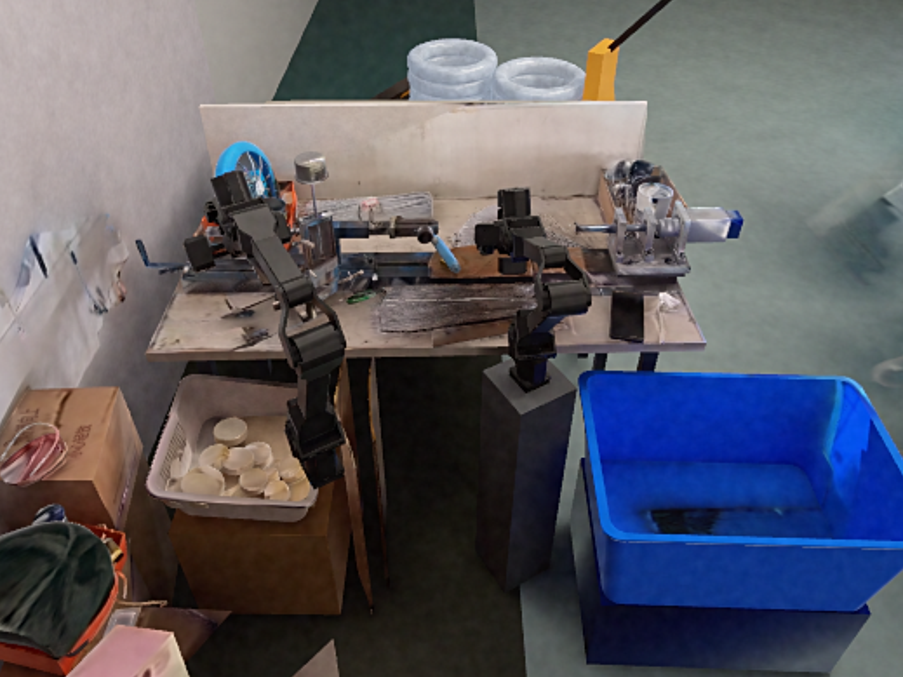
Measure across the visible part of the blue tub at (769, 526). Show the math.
True size ≈ 50.1 cm
Edges: (759, 608), (764, 374)
Size in pixels = √((764 - 759)² + (608 - 374)²) = 234 px
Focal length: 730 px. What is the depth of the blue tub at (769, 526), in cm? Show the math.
Depth = focal length × true size / size in pixels = 730 × 50.1 / 234 = 156.3 cm
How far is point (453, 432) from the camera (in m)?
2.257
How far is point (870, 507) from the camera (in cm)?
154.2
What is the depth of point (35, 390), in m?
1.563
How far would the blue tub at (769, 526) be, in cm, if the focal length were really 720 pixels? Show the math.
Depth = focal length × true size / size in pixels = 720 × 50.1 / 234 = 154.2 cm
